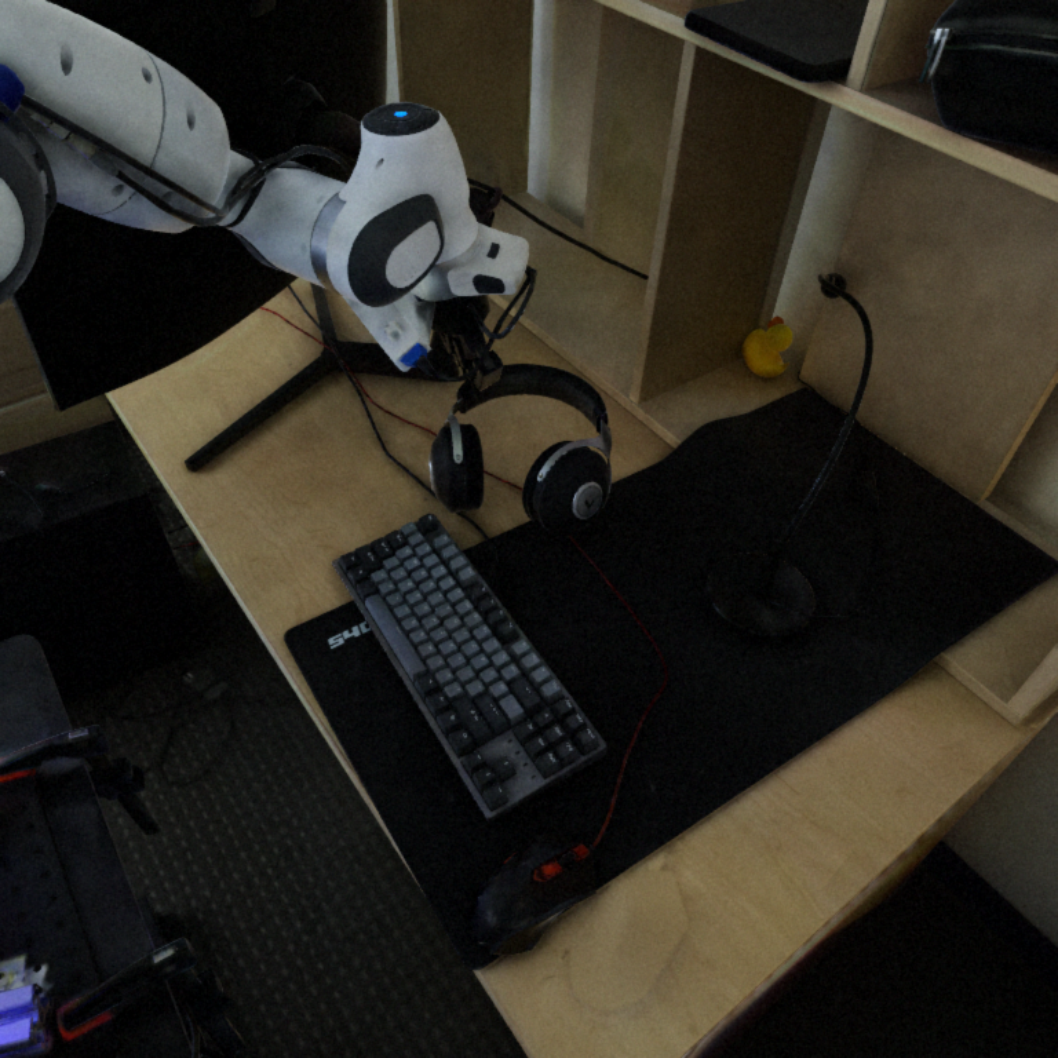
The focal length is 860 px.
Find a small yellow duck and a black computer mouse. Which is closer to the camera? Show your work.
Small yellow duck: at (766, 361), depth ~ 122.7 cm
Black computer mouse: at (555, 868), depth ~ 73.0 cm
Comparison: 73.0 < 122.7
Answer: black computer mouse
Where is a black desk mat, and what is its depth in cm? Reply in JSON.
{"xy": [719, 471], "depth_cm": 109.5}
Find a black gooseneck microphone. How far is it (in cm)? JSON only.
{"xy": [733, 613], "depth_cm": 93.6}
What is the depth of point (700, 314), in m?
1.147
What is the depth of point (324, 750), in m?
1.671
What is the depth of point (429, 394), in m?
1.219
